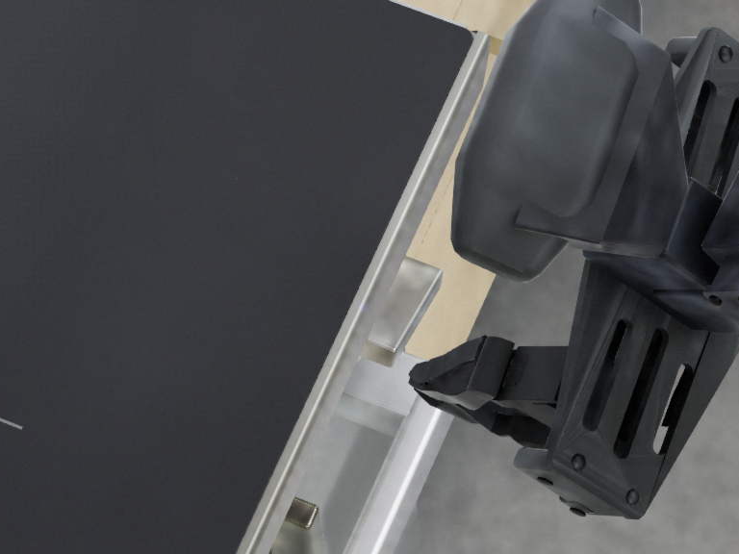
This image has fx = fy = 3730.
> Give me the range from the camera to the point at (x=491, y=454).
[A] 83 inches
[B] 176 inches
A
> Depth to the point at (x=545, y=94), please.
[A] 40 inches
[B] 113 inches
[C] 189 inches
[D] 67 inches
A
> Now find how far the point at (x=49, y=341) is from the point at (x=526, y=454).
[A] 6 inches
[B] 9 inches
B
